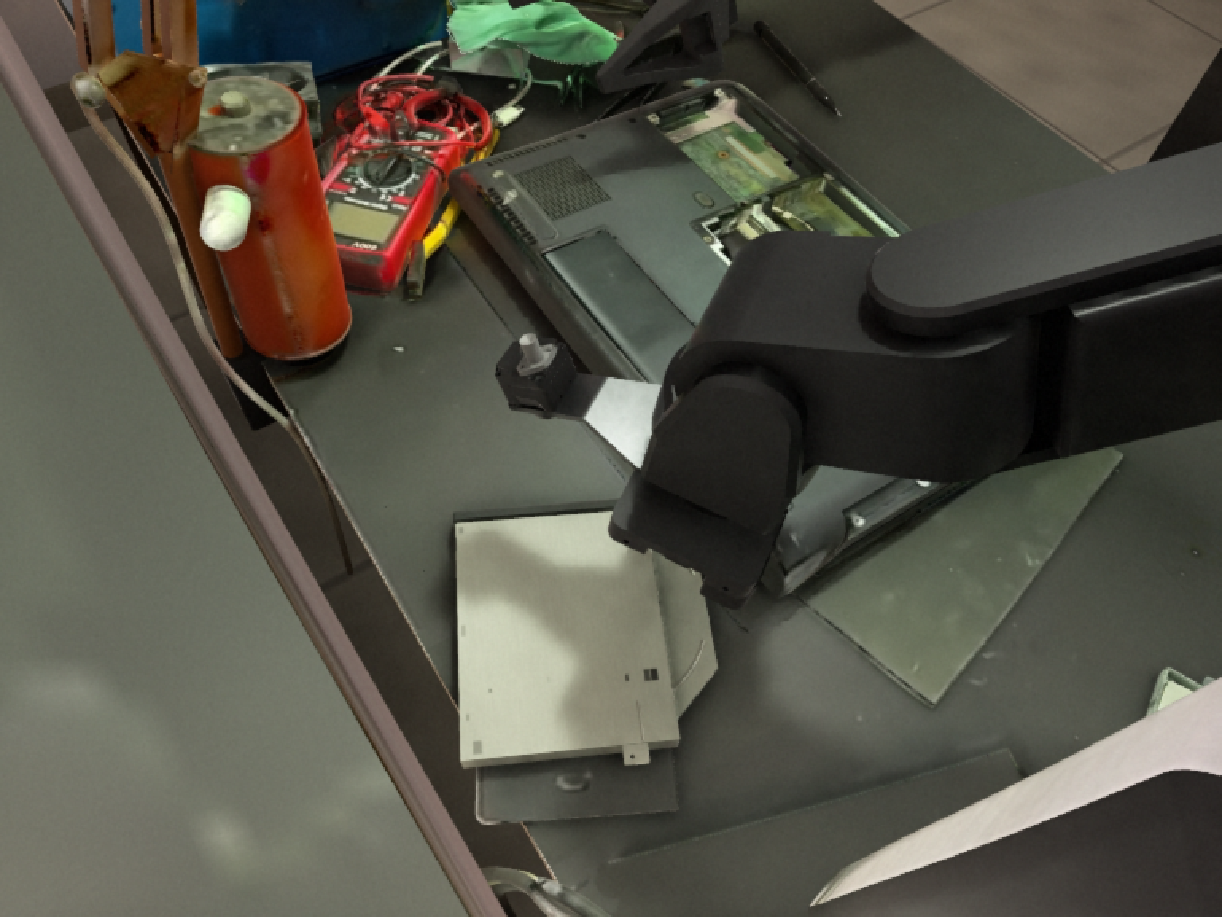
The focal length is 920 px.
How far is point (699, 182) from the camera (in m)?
0.620
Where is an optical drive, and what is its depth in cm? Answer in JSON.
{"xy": [607, 643], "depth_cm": 45.6}
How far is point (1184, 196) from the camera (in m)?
0.263
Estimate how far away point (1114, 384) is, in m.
0.275
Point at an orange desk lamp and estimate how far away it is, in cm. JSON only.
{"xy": [134, 85], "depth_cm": 39.7}
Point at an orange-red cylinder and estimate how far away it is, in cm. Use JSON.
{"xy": [303, 298], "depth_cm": 51.4}
